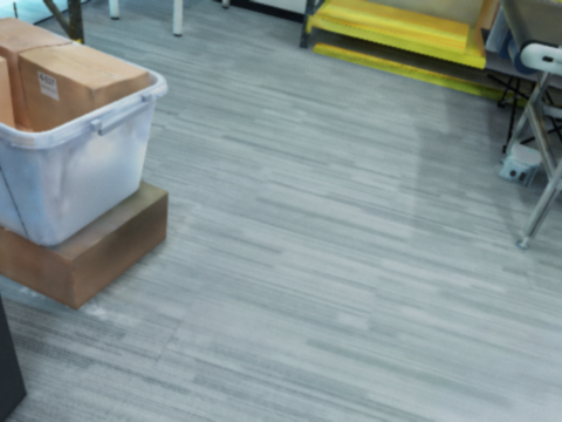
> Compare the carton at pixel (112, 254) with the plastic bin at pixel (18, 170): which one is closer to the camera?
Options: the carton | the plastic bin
the plastic bin
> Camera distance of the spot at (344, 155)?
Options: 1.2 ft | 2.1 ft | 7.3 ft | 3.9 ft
7.3 ft
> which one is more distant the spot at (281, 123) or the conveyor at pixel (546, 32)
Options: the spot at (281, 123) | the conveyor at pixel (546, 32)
the spot at (281, 123)
